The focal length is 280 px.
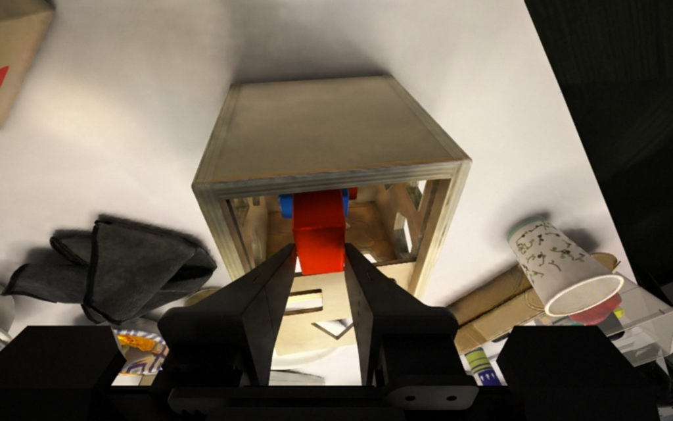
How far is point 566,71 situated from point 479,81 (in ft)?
3.833

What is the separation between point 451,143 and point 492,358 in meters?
0.867

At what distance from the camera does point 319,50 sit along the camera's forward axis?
8.97 inches

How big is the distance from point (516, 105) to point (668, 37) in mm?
1392

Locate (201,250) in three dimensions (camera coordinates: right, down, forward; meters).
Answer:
(-0.161, 0.047, 0.338)

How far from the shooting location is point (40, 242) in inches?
12.28

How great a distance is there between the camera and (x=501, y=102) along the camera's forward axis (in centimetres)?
28.2

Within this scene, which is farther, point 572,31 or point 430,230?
point 572,31

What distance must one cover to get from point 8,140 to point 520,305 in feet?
2.106

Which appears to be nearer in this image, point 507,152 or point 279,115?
point 279,115

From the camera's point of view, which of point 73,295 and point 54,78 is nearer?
point 54,78

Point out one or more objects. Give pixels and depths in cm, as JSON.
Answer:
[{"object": "patterned paper cup", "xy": [579, 281], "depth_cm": 32.0}, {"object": "black cloth", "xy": [117, 266], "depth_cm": 31.4}]

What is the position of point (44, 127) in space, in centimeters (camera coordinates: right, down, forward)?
(-24.3, -6.9, 23.5)

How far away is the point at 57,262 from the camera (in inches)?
13.19

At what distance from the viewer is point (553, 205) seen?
40.1 centimetres

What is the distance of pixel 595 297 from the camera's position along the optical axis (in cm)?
36.6

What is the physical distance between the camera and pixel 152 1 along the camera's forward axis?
193 mm

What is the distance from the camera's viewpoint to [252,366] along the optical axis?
106 mm
